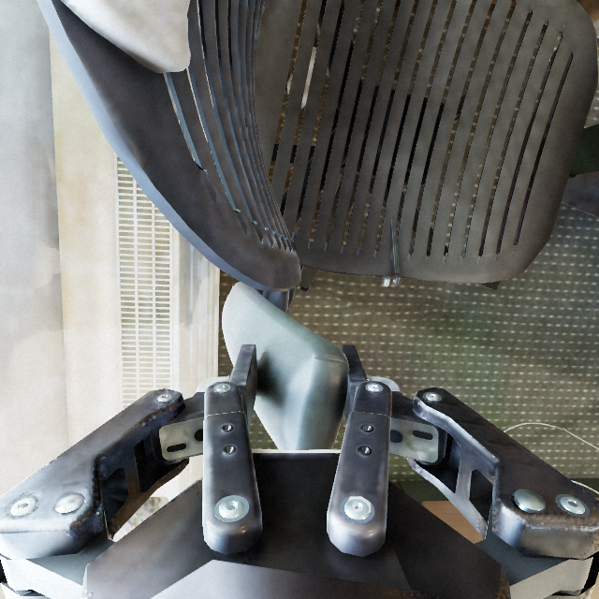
How far is the black chair near (260,241) from where the picture was taken, in centimeters? Tell me briefly.
The black chair near (260,241) sits about 23.4cm away.

Quick one: depth of point (244,374), in centimeters? Tell me briefly.
Its depth is about 14.8cm.

Can you estimate how far the black chair near (260,241) is from point (445,213), in centimeters? Tell me briefly.
~42.5cm

